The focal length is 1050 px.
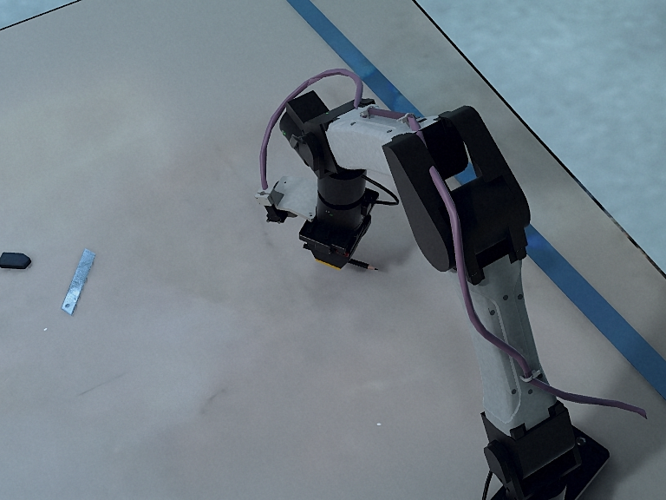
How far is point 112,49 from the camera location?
1.697 m

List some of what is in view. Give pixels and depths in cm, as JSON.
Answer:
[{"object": "small black block", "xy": [13, 258], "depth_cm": 142.8}]

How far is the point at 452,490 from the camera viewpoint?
1177 millimetres

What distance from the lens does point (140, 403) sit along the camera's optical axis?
4.204 ft

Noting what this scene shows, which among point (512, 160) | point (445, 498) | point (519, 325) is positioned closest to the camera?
point (519, 325)

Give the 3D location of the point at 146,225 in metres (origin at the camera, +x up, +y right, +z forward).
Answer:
(0.034, -0.257, 1.459)

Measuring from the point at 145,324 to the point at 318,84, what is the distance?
48.4cm

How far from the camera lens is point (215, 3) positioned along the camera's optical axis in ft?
5.744

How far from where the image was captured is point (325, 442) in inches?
48.34

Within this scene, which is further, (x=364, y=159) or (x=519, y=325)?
(x=364, y=159)

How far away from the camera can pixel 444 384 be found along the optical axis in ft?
4.146

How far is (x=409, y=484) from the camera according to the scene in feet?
3.890

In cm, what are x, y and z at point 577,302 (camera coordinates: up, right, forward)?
(-6.6, 31.0, 131.9)

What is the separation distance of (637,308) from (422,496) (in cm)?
37.2

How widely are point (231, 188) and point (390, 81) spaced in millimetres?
309

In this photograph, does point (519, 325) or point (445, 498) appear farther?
point (445, 498)

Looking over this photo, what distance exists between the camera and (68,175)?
5.018ft

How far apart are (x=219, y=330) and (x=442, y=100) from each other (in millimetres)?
503
